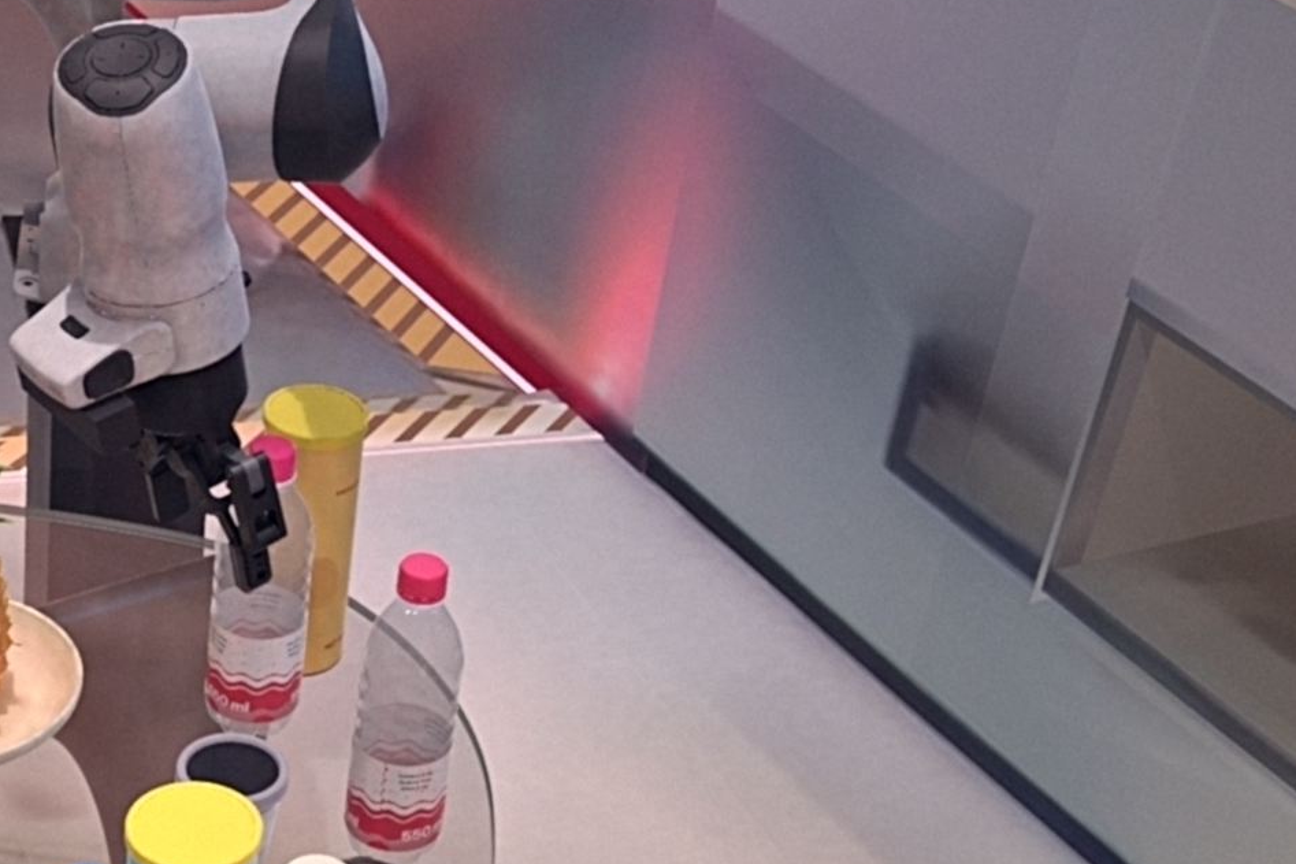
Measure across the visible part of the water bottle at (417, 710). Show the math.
Physical size ~ 6.2 cm
Endpoints: (356, 702), (455, 715)
Size in pixels = sqrt((455 - 356)**2 + (715 - 702)**2) = 100 px
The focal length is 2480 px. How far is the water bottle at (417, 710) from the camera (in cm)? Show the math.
Distance from the camera = focal length * physical size / size in pixels = 2480 * 6.2 / 100 = 153.8 cm
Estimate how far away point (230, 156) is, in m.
1.398
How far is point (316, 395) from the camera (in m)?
1.695
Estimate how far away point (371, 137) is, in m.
1.413
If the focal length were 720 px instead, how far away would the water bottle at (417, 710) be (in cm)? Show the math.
Distance from the camera = focal length * physical size / size in pixels = 720 * 6.2 / 100 = 44.6 cm
